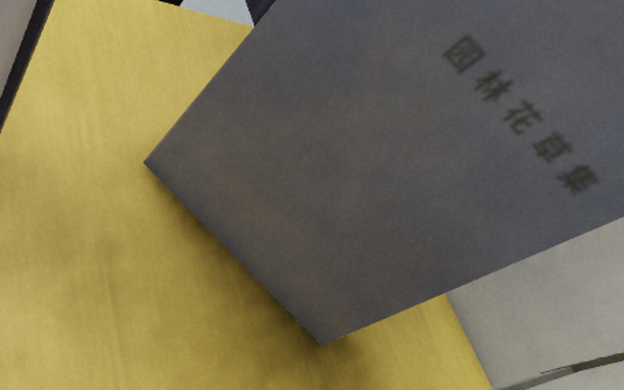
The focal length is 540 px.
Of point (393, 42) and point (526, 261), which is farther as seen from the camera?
point (526, 261)

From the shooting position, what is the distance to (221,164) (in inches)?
12.09

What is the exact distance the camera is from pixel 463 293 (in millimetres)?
462

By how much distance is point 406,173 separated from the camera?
26.8 cm

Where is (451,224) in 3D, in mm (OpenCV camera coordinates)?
(65, 14, 273)

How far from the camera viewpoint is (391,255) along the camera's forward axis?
0.297 metres

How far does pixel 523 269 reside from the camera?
16.93 inches

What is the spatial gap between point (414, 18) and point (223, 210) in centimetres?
15.9

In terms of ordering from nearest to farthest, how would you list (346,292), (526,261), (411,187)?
(411,187)
(346,292)
(526,261)

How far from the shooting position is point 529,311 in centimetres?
42.9

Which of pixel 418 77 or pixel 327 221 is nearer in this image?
pixel 418 77

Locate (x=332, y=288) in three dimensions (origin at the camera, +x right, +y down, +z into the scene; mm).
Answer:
(11, 55, 326)

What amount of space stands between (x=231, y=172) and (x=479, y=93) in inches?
5.45

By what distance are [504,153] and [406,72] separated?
54mm

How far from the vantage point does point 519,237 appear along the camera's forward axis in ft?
0.867

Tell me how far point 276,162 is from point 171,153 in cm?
7.0

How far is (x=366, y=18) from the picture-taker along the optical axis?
235 mm
